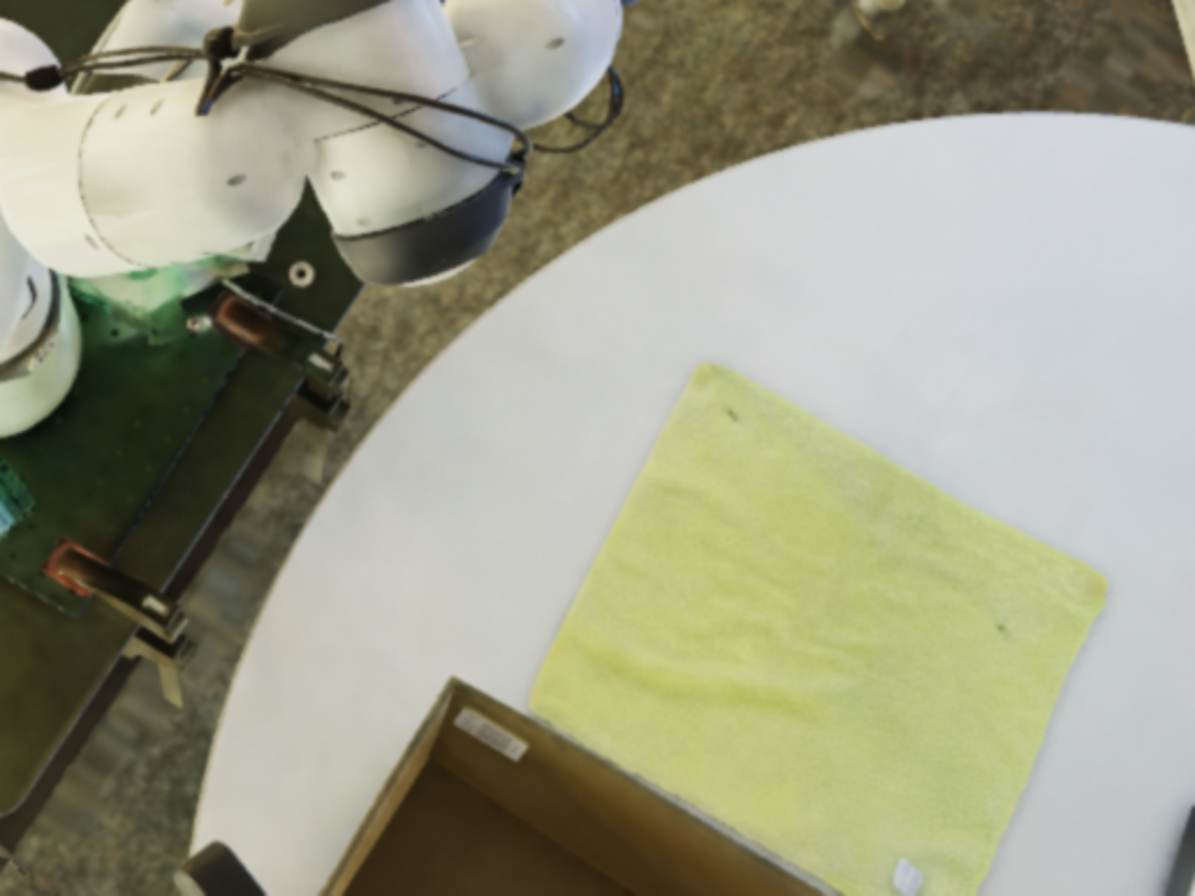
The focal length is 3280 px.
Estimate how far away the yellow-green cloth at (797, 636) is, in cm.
248.5
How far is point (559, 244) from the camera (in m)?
3.344
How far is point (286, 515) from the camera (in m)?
3.240
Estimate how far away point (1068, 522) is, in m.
2.555
